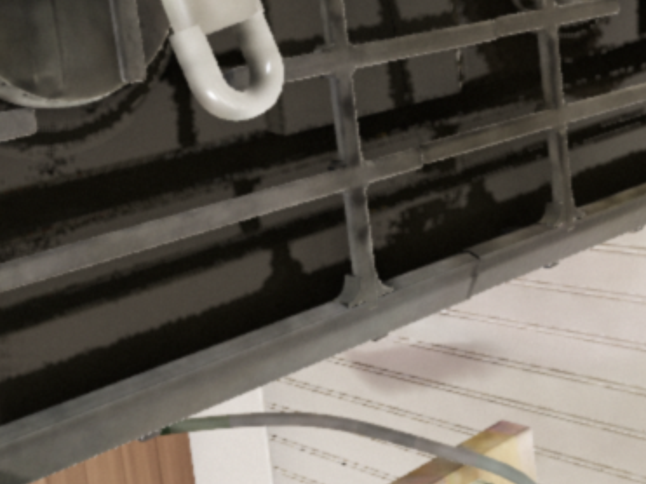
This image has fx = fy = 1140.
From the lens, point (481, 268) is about 0.557 metres away.
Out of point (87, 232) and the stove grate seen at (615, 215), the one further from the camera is the stove grate seen at (615, 215).
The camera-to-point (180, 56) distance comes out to 0.301 metres.
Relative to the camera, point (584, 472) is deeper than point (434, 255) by 0.554 metres.
